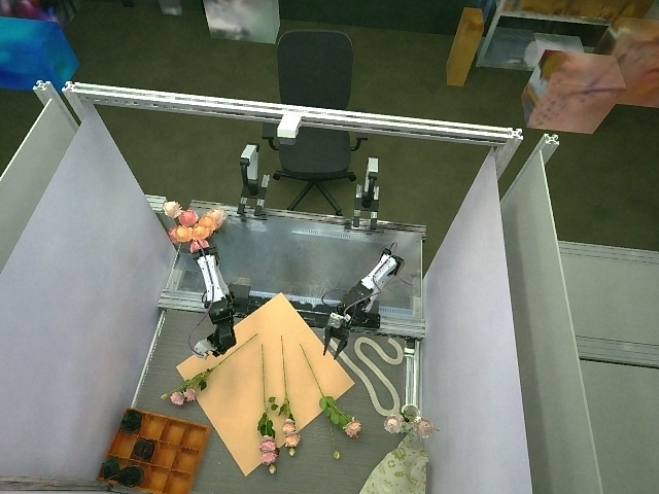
Between the surface at (230, 281) and the pink flower at (271, 451), the one more in the foreground is the pink flower at (271, 451).
Between the pink flower at (271, 451) and the surface at (338, 434), the distance is 28 cm.
The camera's distance to the pink flowers at (178, 398) comes out to 174 cm.
From the viewpoint of this photo, the cream wavy strip at (395, 399) is 181 cm away.
